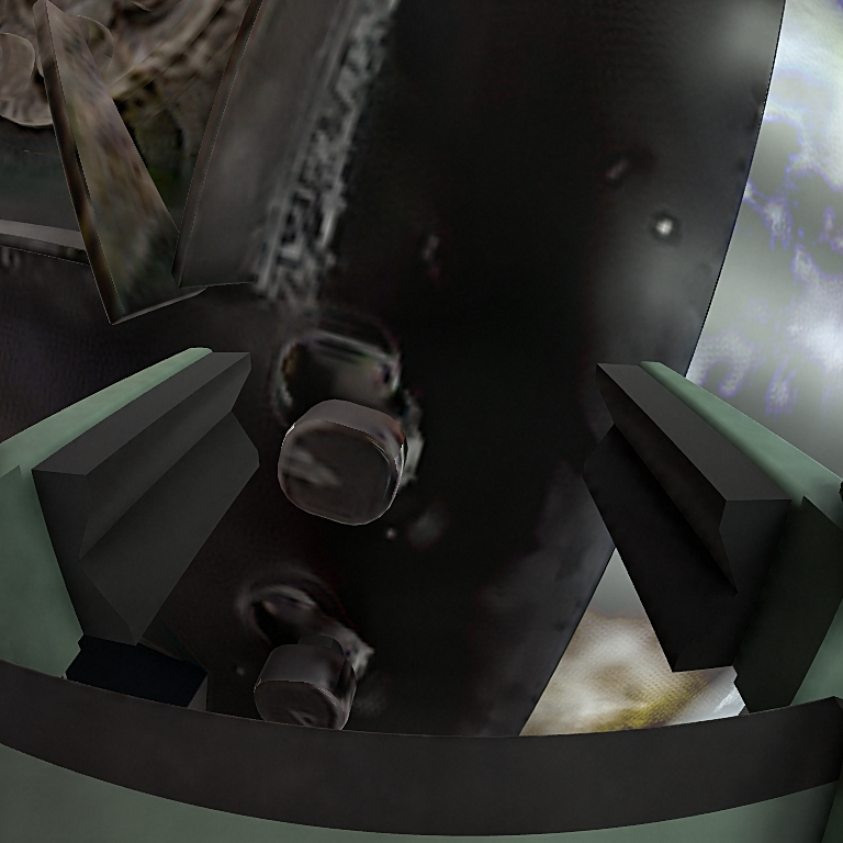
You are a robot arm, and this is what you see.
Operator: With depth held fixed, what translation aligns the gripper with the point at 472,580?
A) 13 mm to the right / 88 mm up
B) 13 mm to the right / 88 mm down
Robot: B
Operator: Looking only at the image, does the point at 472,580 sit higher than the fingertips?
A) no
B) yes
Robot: A
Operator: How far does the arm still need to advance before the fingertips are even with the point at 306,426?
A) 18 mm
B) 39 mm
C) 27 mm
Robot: B
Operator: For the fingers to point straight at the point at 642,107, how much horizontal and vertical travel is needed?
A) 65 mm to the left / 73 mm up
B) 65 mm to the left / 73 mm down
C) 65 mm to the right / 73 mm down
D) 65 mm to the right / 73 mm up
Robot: D
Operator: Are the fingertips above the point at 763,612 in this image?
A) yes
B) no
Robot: A
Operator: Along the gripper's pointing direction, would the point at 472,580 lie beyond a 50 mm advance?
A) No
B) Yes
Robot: B
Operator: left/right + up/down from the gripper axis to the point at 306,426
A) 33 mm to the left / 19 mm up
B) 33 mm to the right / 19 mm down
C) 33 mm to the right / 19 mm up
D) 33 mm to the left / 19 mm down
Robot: D
